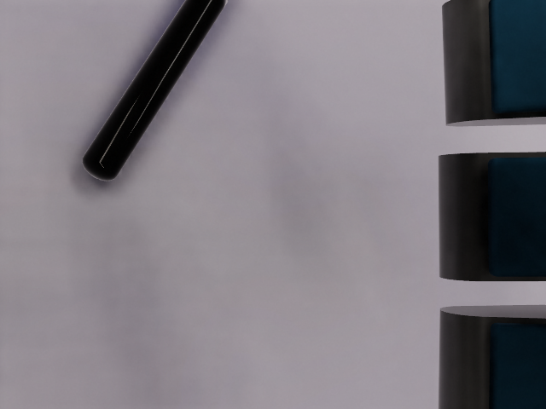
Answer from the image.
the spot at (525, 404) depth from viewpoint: 0.119 m.
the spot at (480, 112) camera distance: 0.126 m.
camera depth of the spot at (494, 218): 0.120 m.
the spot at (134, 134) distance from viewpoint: 0.196 m.
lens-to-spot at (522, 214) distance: 0.120 m.
